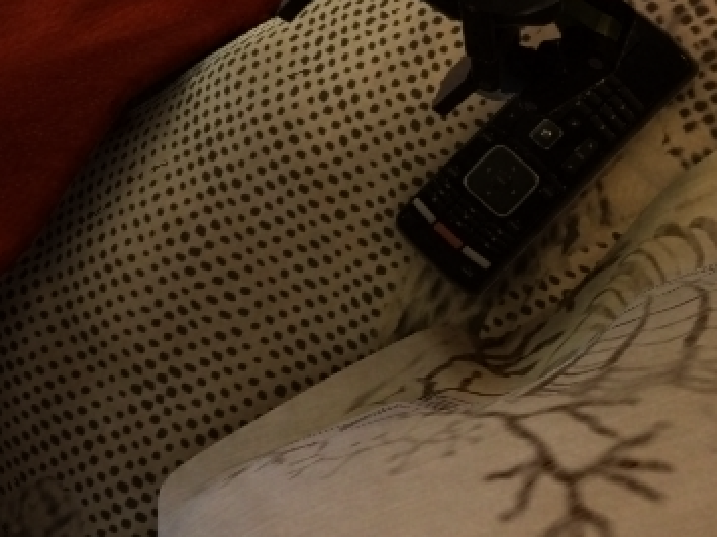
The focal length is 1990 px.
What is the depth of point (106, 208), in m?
0.924
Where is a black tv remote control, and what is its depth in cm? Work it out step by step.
Location: (435, 229)
Edge pixels: (428, 264), (664, 28)
Apparent size = √((664 − 428)² + (264 − 28)²) = 334 px
True size ≈ 15.0 cm
Depth = focal length × true size ÷ apparent size = 1990 × 15.0 ÷ 334 = 89.4 cm
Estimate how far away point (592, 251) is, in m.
0.887
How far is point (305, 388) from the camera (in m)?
0.894
